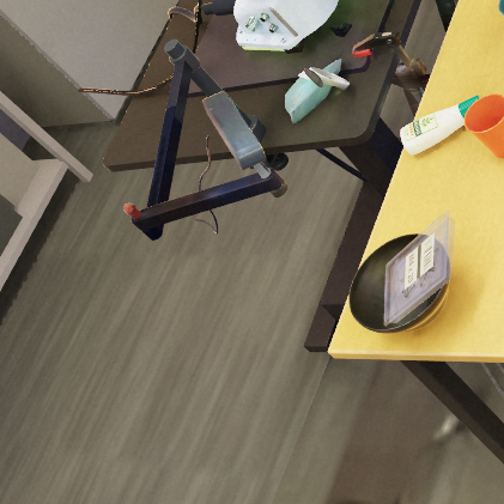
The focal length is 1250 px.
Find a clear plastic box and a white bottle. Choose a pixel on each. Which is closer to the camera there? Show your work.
Clear plastic box: at (427, 268), depth: about 181.2 cm
White bottle: at (438, 123), depth: about 206.1 cm
Compare the depths: 181.2 < 206.1
Closer: clear plastic box
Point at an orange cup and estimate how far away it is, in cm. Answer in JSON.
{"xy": [491, 121], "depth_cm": 200.2}
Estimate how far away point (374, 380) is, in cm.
289.0
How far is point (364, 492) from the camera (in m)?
2.72
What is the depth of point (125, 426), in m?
3.23
